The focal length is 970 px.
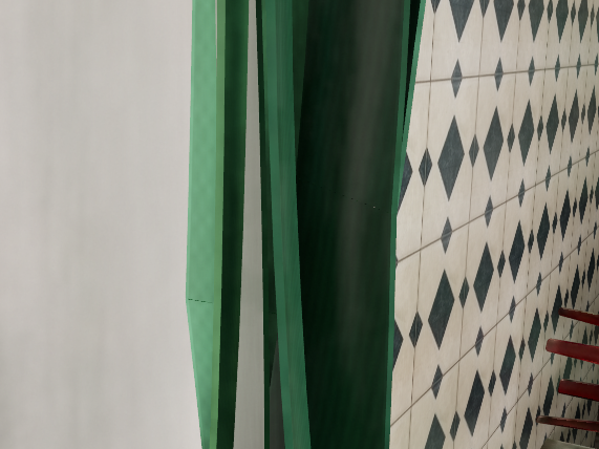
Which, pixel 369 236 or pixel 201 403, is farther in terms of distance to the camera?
pixel 201 403

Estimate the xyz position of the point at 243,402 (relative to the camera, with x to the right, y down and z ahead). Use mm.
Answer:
(-5, 17, 92)

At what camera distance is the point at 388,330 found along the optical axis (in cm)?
7.5

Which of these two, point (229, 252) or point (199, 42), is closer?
point (229, 252)

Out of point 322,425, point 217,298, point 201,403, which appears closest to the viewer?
point 217,298

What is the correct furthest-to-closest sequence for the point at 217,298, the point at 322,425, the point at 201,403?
the point at 201,403 > the point at 322,425 > the point at 217,298

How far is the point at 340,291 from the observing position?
81 mm

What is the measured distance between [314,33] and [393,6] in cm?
1.4

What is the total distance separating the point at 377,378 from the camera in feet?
0.254

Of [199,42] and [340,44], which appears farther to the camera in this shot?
[199,42]

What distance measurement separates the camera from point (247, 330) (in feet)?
0.292

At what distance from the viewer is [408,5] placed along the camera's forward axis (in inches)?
2.69

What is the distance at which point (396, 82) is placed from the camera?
7.0 centimetres

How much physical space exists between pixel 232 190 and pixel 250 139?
1.6 cm

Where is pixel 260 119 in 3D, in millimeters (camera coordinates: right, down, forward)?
(-3, -9, 80)

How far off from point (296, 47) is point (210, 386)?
0.129 ft

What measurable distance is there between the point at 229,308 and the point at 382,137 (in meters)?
0.017

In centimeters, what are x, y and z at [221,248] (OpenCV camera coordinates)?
(-0.5, 0.2, 6.4)

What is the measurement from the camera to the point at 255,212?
0.084 meters

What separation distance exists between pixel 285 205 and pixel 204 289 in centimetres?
4.6

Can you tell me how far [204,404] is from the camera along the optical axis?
4.35 inches

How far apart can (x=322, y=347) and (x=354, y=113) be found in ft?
0.071

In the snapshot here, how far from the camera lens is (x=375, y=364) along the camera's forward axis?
77 millimetres
